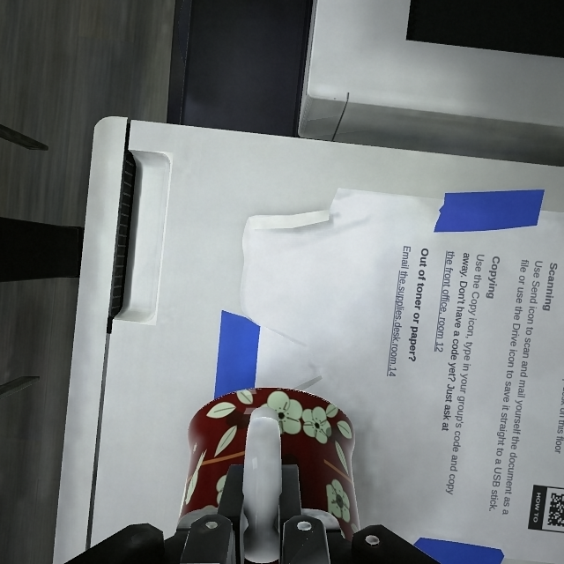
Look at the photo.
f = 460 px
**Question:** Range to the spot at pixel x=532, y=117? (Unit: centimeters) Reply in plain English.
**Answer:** I'd estimate 26.4 centimeters.

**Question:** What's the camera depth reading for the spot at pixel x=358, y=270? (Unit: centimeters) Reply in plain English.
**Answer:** It's 28.2 centimeters away.

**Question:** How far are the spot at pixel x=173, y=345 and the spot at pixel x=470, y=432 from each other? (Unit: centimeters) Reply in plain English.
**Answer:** 19.1 centimeters

